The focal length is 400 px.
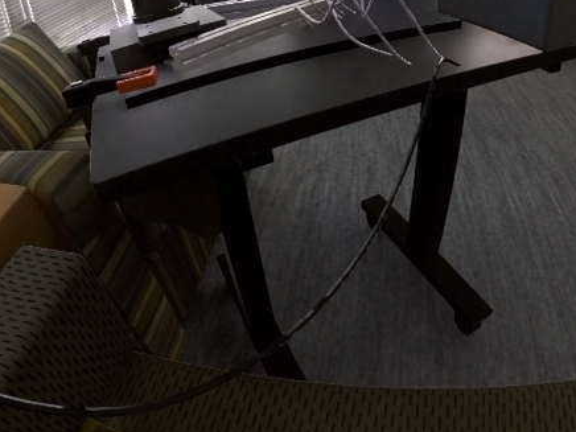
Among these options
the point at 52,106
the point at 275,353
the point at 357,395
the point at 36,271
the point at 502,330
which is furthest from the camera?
the point at 52,106

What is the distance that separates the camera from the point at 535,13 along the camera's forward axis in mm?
376

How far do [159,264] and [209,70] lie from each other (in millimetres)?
595

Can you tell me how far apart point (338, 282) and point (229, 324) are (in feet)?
2.793

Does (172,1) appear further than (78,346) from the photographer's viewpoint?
Yes

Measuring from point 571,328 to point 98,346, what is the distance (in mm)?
1105

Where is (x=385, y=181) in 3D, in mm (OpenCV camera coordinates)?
(357, -123, 1417)

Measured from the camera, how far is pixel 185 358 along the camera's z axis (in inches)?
37.74

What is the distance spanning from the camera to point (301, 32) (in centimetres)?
45.2

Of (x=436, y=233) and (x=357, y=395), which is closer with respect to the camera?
(x=357, y=395)

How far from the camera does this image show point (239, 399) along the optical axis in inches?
16.61

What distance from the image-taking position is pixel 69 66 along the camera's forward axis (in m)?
1.079

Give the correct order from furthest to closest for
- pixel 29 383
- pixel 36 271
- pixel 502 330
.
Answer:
pixel 502 330 → pixel 36 271 → pixel 29 383

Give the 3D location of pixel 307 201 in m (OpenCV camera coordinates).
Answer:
(0.067, -0.051, 1.379)

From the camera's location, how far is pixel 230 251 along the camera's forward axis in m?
0.678

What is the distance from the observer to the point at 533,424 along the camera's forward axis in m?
0.344

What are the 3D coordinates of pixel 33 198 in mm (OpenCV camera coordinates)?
(-359, -18, 478)

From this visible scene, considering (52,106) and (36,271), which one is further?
(52,106)

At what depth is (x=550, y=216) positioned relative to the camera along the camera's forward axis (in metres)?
1.179

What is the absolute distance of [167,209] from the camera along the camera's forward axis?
1.473 ft

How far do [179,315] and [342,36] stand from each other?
2.629 ft

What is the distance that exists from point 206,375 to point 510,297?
0.896m

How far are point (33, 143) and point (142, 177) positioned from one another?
2.843 feet
